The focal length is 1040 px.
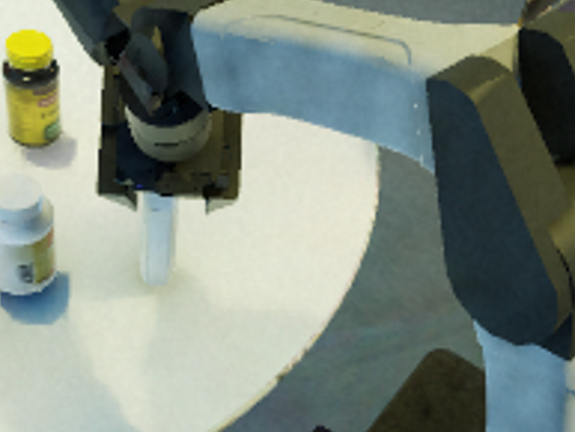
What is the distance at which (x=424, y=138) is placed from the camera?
1.523 feet

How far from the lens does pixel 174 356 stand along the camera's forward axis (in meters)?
0.857

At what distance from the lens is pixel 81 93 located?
1059 millimetres

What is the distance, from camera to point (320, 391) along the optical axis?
6.975ft

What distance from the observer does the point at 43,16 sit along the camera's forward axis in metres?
1.135

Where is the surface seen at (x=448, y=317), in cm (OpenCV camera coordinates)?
(35.9, 22.6, 230.2)

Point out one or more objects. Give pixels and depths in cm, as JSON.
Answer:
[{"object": "white bottle", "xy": [162, 251], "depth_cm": 86.9}]

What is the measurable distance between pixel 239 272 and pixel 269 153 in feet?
0.516

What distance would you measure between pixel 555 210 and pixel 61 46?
0.778 metres

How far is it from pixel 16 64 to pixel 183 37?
0.399 m

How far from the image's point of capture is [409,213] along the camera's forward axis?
98.64 inches

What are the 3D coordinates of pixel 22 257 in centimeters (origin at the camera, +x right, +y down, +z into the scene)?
(-20.9, 3.3, 84.5)

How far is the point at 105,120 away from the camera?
0.772 metres

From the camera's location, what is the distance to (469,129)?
421 millimetres

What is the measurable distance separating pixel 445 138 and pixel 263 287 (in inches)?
19.64
